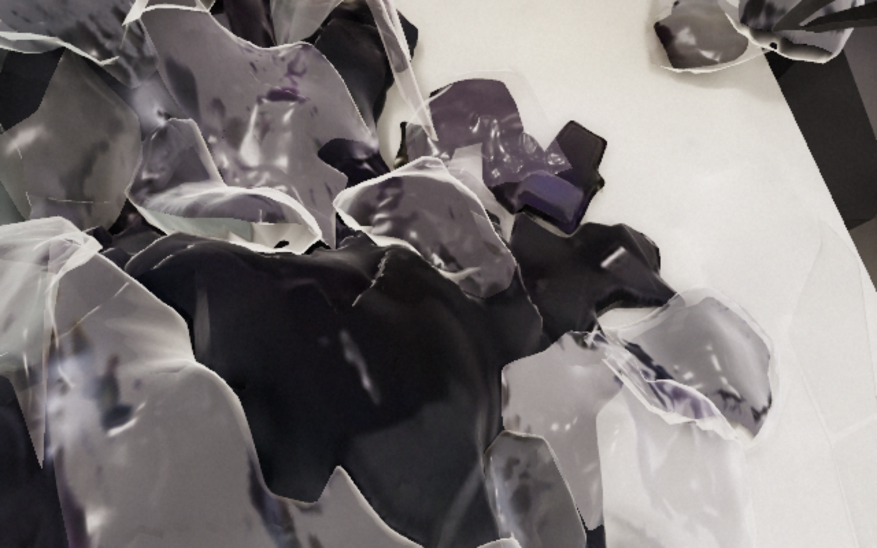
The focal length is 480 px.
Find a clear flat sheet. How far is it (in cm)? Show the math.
Location: (829, 282)
Edges: (817, 253), (841, 431)
Size in pixels = sqrt((841 - 817)^2 + (431 - 253)^2) = 180 px
Actual size: about 13.0 cm
Distance = focal length * actual size / size in pixels = 480 * 13.0 / 180 = 34.7 cm
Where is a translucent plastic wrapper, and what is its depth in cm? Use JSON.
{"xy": [187, 204], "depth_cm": 21.8}
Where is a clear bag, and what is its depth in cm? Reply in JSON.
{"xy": [591, 392], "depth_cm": 29.2}
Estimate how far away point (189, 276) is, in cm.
19.5
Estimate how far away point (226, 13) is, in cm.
31.4
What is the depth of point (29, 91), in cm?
26.7
